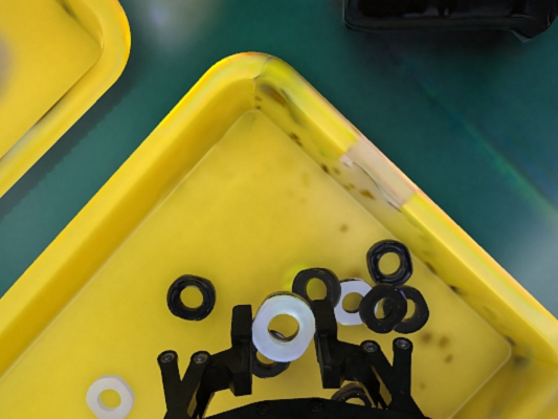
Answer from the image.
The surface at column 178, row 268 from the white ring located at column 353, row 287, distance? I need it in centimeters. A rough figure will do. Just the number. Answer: 10
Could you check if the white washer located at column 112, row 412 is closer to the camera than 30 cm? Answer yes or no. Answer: yes
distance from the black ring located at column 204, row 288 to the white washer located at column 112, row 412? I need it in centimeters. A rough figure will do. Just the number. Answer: 9
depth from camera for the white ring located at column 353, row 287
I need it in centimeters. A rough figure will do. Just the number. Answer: 24
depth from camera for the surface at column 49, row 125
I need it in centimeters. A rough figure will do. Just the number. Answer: 21
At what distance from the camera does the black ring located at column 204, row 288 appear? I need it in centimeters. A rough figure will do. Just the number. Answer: 24
